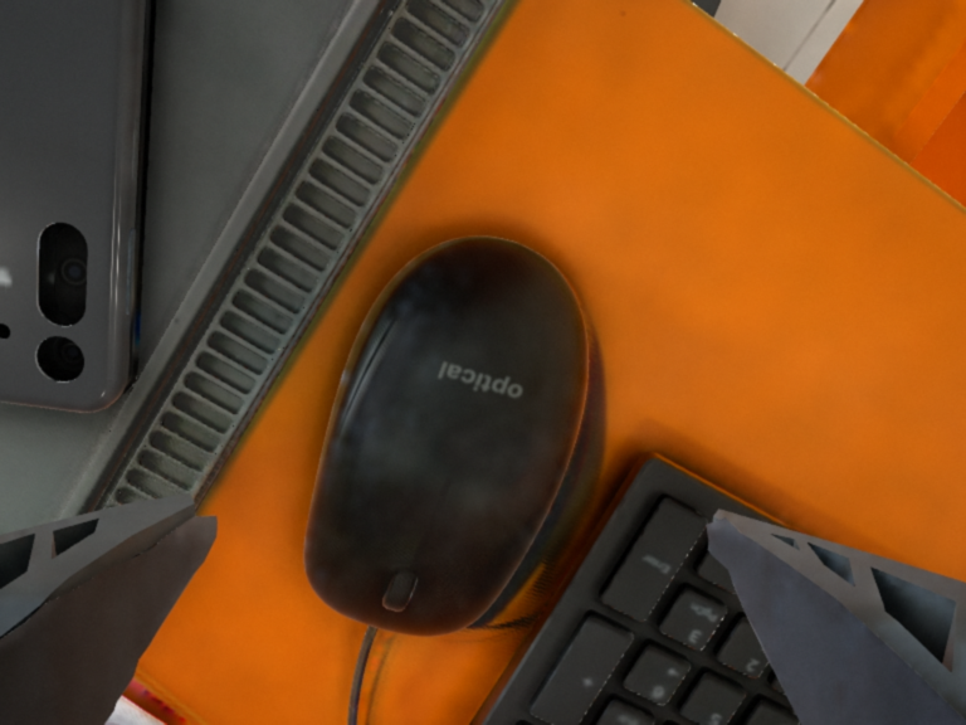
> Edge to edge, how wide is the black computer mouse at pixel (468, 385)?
Looks like 59mm.
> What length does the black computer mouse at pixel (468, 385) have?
around 107mm
